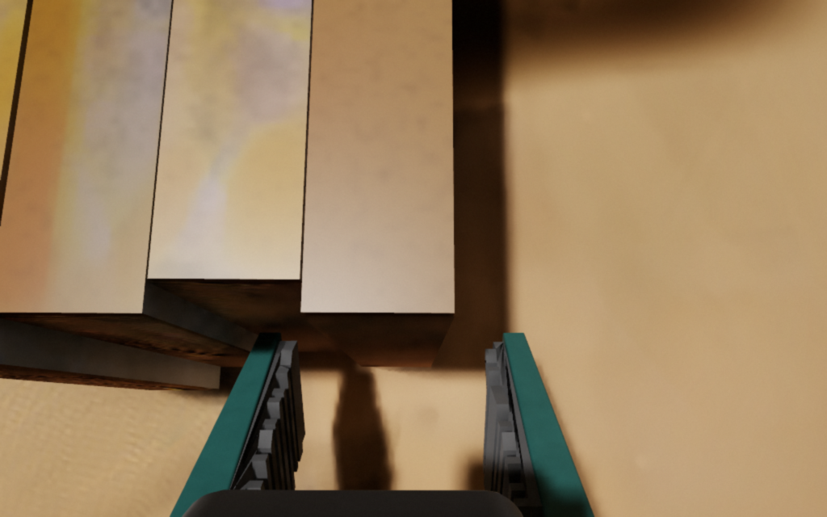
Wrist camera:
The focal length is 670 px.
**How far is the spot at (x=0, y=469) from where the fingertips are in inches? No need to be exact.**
5 in

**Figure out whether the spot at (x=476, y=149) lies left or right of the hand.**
Right

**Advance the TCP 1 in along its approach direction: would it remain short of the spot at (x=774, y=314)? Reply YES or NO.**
YES

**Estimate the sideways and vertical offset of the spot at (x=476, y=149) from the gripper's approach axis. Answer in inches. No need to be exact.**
1 in to the right, then 1 in up

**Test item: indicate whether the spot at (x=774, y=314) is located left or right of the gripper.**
Right

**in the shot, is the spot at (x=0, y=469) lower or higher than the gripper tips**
Lower

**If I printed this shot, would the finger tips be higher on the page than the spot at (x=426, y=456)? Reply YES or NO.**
YES

